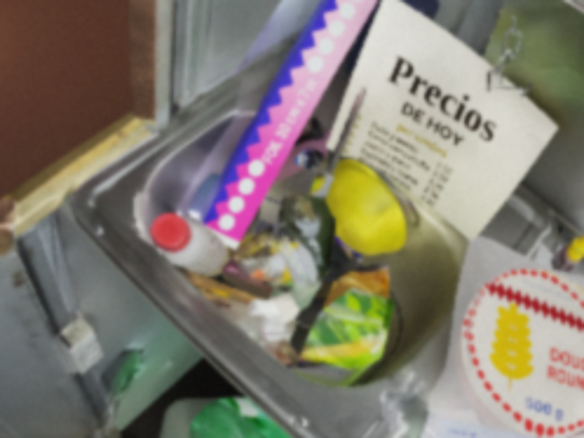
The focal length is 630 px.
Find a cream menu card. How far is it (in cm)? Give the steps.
Pixel: (479, 165)
Opposite edges: (354, 68), (522, 176)
Size in the image = √((522 - 354)² + (176 - 68)²) = 200 px
Actual size ≈ 20.5 cm
Distance from the camera = focal length × actual size / size in the image = 630 × 20.5 / 200 = 64.6 cm
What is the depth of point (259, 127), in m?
0.68
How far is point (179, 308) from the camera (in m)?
0.54
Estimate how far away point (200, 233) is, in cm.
58.8
